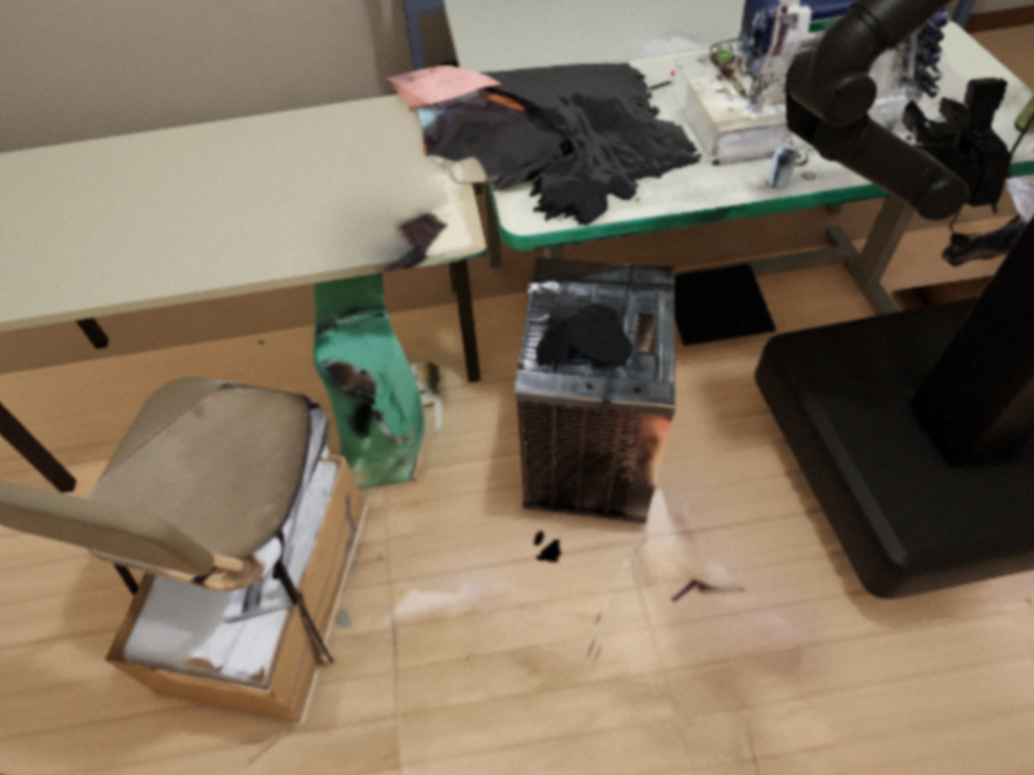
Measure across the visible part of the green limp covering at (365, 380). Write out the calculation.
Actual span ≈ 18.5 cm
Edges: (327, 392), (410, 368)
Span in the image = √((410 − 327)² + (392 − 368)²) = 86 px
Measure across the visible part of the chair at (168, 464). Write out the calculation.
Actual span ≈ 43.7 cm
Edges: (125, 583), (201, 377)
Span in the image = √((201 − 125)² + (583 − 377)²) = 220 px
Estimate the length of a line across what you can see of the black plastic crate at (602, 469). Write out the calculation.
Actual span ≈ 29.3 cm
Edges: (515, 384), (675, 396)
Span in the image = √((675 − 515)² + (396 − 384)²) = 160 px
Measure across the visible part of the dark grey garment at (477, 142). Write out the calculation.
Actual span ≈ 25.3 cm
Edges: (430, 158), (543, 122)
Span in the image = √((543 − 430)² + (158 − 122)²) = 119 px
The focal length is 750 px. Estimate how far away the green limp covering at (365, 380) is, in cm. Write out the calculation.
Distance from the camera = focal length × actual span / span in the image = 750 × 18.5 / 86 = 161.3 cm
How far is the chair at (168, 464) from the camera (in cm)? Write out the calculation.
Distance from the camera = focal length × actual span / span in the image = 750 × 43.7 / 220 = 149.0 cm
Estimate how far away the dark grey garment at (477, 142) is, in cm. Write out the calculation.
Distance from the camera = focal length × actual span / span in the image = 750 × 25.3 / 119 = 159.5 cm
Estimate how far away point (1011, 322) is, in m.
1.292
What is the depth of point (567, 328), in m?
1.419
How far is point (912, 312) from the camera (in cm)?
179.3
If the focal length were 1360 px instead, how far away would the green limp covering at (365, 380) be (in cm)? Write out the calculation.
Distance from the camera = focal length × actual span / span in the image = 1360 × 18.5 / 86 = 292.6 cm
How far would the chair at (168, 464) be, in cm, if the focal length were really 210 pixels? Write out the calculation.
Distance from the camera = focal length × actual span / span in the image = 210 × 43.7 / 220 = 41.7 cm
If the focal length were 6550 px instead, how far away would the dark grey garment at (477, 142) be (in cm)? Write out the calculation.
Distance from the camera = focal length × actual span / span in the image = 6550 × 25.3 / 119 = 1392.6 cm
